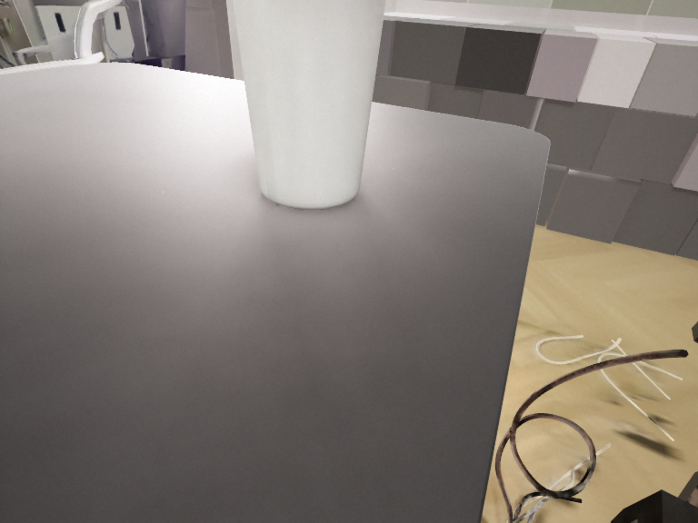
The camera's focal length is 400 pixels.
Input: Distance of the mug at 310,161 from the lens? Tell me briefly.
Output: Maybe 0.231 metres.
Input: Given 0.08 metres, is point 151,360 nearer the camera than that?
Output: no
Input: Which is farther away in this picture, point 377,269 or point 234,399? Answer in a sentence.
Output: Point 377,269 is more distant.
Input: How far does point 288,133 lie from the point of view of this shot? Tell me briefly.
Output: Around 0.222 metres.
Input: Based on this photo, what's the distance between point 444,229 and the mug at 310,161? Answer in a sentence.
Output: That's roughly 0.090 metres.
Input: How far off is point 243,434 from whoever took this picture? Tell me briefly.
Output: Close to 0.125 metres.
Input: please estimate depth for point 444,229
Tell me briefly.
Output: Maybe 0.242 metres.
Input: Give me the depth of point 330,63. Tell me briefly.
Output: Approximately 0.201 metres.
